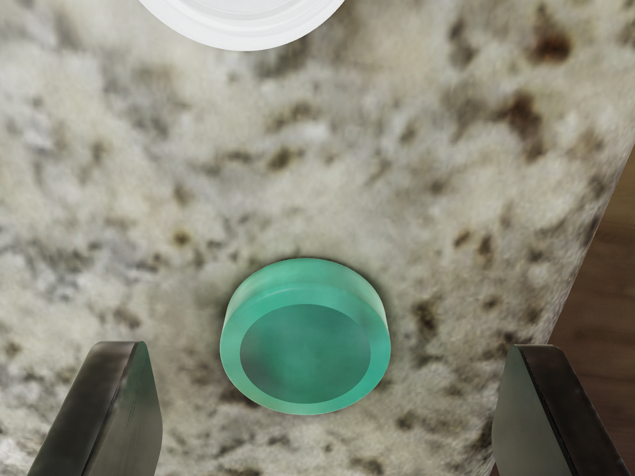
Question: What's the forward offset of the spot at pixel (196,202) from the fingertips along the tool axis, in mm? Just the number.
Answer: 22

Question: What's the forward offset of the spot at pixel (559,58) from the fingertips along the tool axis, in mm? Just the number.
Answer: 23

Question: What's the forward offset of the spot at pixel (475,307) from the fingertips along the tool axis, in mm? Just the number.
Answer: 22

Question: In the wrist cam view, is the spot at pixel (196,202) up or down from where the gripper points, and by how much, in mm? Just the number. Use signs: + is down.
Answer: -18

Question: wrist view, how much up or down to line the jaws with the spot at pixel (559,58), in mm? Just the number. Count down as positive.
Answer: -42

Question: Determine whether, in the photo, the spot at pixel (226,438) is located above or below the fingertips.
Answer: below

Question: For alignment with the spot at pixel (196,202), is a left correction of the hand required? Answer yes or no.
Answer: yes

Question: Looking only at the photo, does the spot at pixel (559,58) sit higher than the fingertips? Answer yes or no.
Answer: yes

